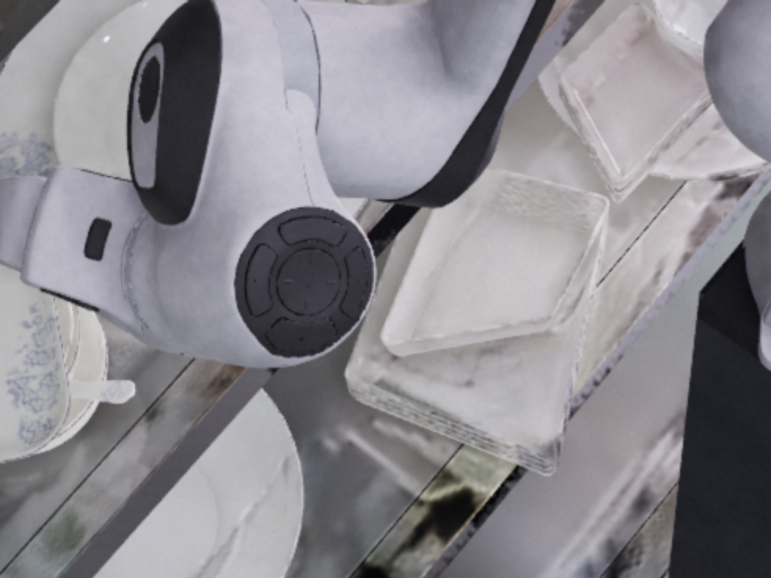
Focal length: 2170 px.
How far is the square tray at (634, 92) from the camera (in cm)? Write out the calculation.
Physical size ≈ 11.6 cm
Opposite edges: (584, 143), (683, 44)
Size in pixels = √((683 − 584)² + (143 − 44)²) = 140 px
Depth = focal length × physical size ÷ size in pixels = 2170 × 11.6 ÷ 140 = 179.8 cm
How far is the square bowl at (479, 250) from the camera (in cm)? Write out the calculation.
Physical size ≈ 14.6 cm
Opposite edges: (462, 345), (534, 177)
Size in pixels = √((534 − 462)² + (345 − 177)²) = 183 px
Depth = focal length × physical size ÷ size in pixels = 2170 × 14.6 ÷ 183 = 173.1 cm
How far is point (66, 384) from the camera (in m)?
1.28
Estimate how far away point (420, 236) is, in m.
1.77
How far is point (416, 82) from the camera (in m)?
1.04
